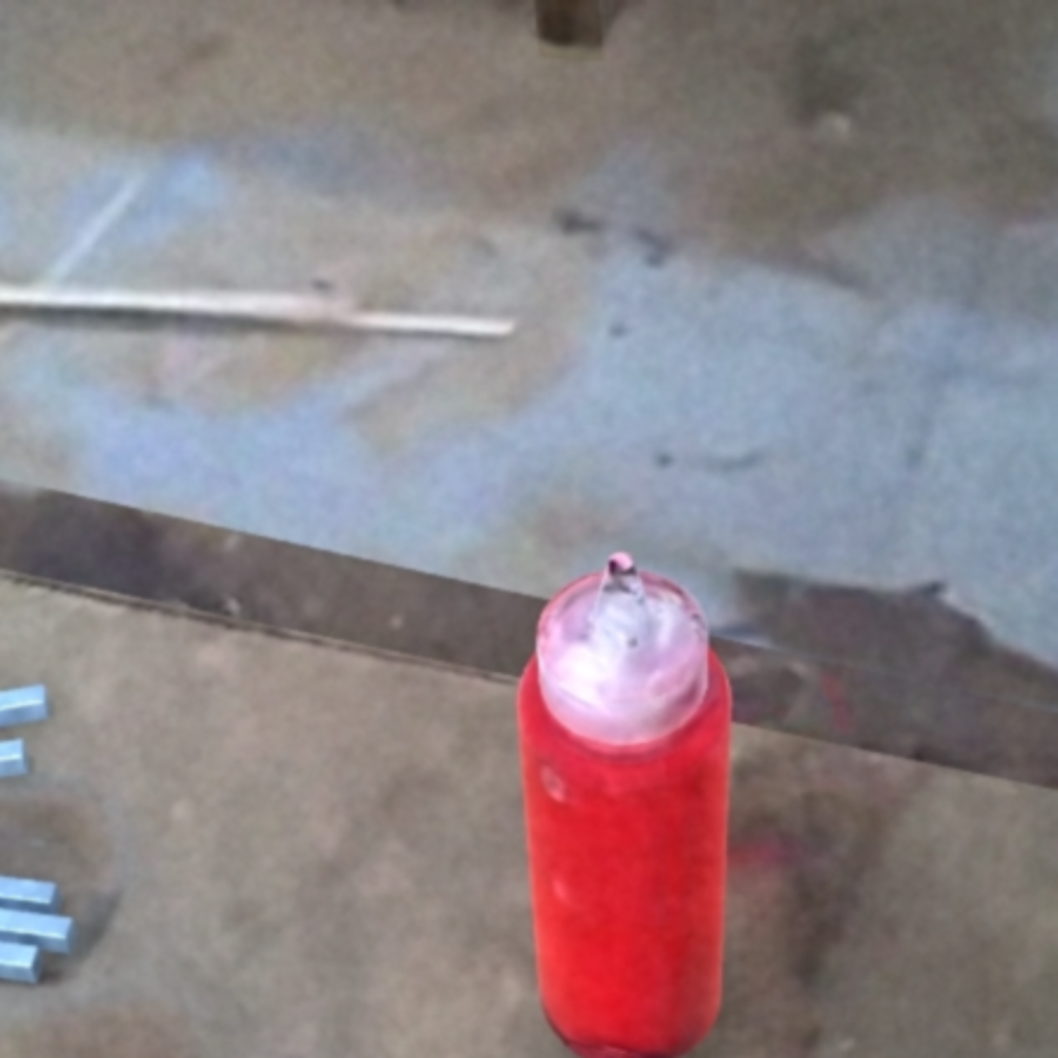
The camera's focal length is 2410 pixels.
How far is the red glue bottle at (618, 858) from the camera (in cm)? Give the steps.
Actual span: about 5.5 cm
Endpoints: (529, 860), (726, 857)
Apparent span = sqrt((726 - 529)^2 + (860 - 857)^2) = 197 px
Depth = focal length * actual span / apparent span = 2410 * 5.5 / 197 = 67.3 cm
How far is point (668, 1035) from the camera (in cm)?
72.6
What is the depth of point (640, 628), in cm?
60.8
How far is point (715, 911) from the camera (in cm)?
69.6
